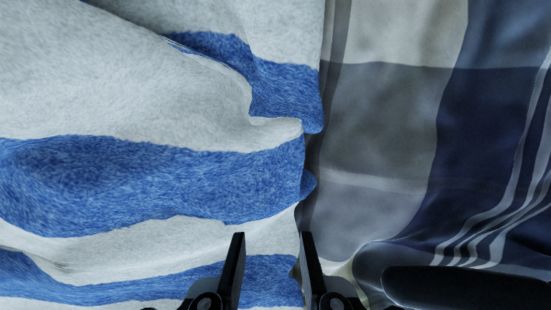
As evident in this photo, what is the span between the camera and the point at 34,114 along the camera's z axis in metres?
0.093

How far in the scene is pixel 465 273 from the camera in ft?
0.447

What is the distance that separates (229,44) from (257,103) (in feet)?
0.106

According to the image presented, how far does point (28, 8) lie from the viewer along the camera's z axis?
7.9 centimetres

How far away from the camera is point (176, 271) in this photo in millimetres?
137

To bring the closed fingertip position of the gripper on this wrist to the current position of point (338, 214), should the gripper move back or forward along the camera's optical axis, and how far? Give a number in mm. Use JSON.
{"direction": "forward", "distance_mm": 31}

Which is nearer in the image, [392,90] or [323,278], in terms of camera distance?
[323,278]

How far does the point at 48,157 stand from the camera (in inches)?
3.96

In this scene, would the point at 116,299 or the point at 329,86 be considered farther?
the point at 116,299

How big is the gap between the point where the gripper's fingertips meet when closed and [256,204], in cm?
2.5

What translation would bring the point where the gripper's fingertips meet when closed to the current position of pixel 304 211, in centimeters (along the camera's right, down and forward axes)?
(2.5, -0.7, 4.0)

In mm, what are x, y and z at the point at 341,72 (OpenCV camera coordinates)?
(40, -49, 116)

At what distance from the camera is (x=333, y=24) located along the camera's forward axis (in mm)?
104

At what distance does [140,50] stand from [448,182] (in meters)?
0.200

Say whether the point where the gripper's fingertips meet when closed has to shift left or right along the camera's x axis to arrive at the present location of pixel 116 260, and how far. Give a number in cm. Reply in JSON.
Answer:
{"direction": "left", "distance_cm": 9.7}

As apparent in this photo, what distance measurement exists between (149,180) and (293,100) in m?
0.091

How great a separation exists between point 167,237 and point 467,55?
0.211 meters

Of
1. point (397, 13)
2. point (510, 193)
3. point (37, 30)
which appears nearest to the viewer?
point (37, 30)

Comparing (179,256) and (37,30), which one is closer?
(37,30)

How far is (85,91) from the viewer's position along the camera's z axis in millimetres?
92

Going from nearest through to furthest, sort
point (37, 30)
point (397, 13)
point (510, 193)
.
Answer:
point (37, 30) → point (397, 13) → point (510, 193)

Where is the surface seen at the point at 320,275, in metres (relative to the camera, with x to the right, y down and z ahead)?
(0.019, 0.052, 0.084)

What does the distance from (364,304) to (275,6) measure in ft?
0.824

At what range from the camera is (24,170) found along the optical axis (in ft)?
0.330

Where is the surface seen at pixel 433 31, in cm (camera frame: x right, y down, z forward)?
(9.5, -7.4, 11.6)

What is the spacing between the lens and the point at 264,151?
4.45 inches

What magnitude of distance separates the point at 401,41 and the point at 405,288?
6.56 inches
